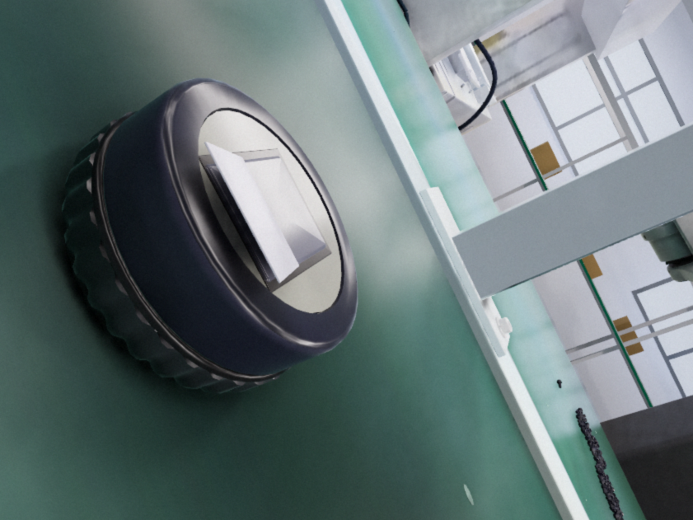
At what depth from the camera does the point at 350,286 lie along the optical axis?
109mm

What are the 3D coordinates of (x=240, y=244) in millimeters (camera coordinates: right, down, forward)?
(-16, -2, 82)

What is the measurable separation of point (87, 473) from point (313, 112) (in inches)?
6.44

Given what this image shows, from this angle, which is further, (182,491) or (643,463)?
(643,463)

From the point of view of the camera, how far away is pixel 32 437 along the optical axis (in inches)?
2.76

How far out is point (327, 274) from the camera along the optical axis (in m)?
0.103

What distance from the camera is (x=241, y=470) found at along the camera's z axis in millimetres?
98

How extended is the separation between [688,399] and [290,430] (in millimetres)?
921

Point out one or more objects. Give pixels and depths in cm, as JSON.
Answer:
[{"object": "grey metal post", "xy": [592, 199], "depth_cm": 26.0}]

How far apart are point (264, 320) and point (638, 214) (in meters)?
0.236

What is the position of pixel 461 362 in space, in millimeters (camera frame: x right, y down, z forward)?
(53, 47, 244)

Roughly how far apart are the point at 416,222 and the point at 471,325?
6.3 centimetres

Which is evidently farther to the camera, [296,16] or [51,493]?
[296,16]

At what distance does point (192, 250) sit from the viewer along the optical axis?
0.241 ft

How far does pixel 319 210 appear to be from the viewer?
0.113 m

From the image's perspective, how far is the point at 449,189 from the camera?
38.1 cm

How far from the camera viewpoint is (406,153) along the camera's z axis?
11.81 inches

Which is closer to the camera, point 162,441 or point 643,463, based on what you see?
point 162,441
